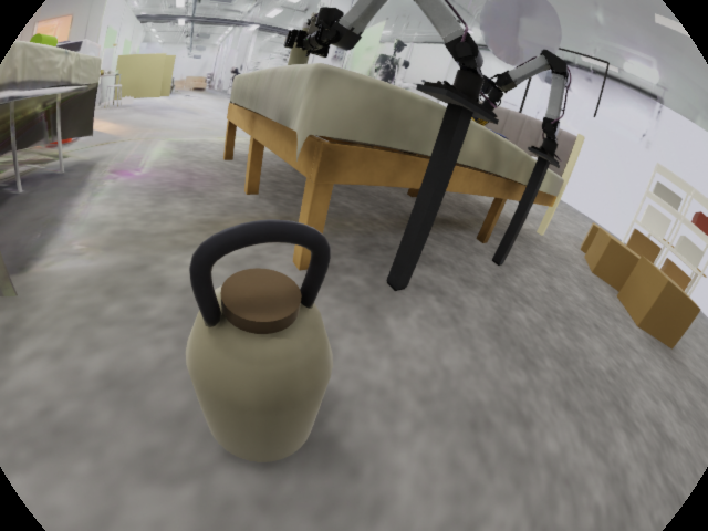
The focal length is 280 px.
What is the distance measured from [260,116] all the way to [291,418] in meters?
0.91

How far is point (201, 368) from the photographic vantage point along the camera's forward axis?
0.21 metres

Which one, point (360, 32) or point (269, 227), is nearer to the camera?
point (269, 227)

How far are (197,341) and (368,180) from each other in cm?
54.7

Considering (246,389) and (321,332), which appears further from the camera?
(321,332)

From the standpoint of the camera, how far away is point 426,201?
611 millimetres

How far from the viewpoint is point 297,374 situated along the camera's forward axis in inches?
8.72

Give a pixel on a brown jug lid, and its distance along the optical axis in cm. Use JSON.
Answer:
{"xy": [251, 308], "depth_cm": 21.5}

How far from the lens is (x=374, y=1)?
484 millimetres

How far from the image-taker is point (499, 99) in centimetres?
90.2

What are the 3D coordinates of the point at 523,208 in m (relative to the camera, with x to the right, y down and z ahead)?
(0.672, -0.226, 0.956)

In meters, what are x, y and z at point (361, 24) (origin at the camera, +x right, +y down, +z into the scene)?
(0.019, -0.629, 0.544)

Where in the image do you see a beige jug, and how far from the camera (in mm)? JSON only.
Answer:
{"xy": [278, 404], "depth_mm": 216}

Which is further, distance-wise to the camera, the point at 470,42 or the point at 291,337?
the point at 470,42

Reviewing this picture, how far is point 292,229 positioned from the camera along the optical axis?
8.14 inches

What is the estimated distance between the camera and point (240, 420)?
0.21 m

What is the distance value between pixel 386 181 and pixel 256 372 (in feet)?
1.95

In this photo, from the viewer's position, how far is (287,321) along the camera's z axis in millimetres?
223

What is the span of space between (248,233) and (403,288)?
60.8 centimetres
